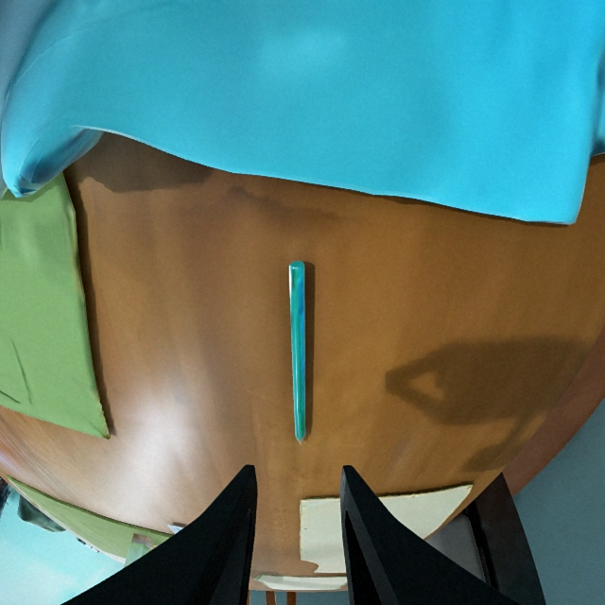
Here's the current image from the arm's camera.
(1) For my depth test, please say which of the teal writing utensil @ (301, 333) and the spot at pixel (134, 83) is the farther object.
Solution: the teal writing utensil @ (301, 333)
(2) Give me the depth of the spot at pixel (449, 553). (in centimeters)
Solution: about 38.5 cm
(3) How far does the teal writing utensil @ (301, 333) sit from the spot at pixel (357, 32), in centimeters?
Solution: about 12.5 cm
(4) Is the spot at pixel (458, 27) at less than 3.2 cm from the camera? Write 1 for yes and 0 for no.
Solution: 0
(5) Work out how far the spot at pixel (547, 90) is from the spot at pixel (292, 47). (in centimeters)
Solution: about 9.8 cm
